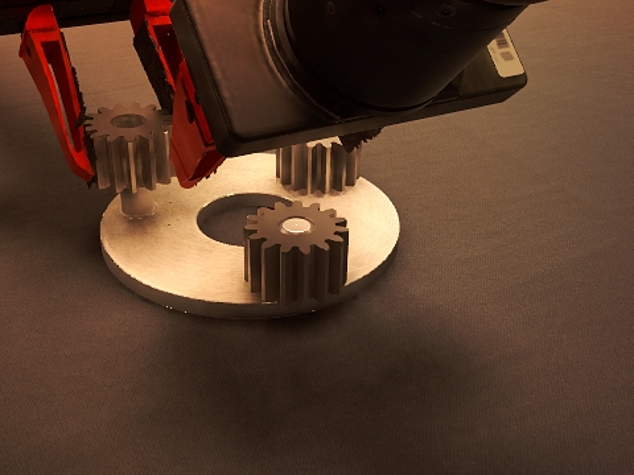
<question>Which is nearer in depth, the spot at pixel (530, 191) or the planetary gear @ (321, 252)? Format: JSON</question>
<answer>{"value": "planetary gear @ (321, 252)"}</answer>
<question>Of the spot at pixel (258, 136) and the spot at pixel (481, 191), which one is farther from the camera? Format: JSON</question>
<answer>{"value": "spot at pixel (481, 191)"}</answer>
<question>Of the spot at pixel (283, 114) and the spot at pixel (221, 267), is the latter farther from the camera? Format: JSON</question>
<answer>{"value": true}</answer>
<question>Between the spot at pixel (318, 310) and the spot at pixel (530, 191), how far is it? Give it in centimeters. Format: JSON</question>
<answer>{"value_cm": 15.3}</answer>
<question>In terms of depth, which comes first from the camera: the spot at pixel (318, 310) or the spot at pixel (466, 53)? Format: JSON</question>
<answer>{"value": "spot at pixel (466, 53)"}</answer>
